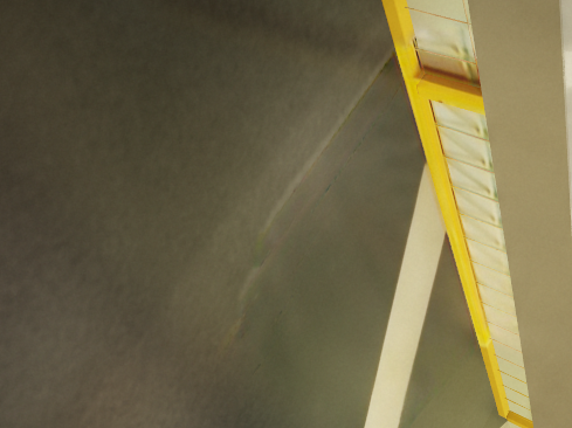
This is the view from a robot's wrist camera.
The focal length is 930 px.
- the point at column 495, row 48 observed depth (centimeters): 18
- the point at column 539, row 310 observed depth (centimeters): 26
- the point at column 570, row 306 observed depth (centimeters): 24
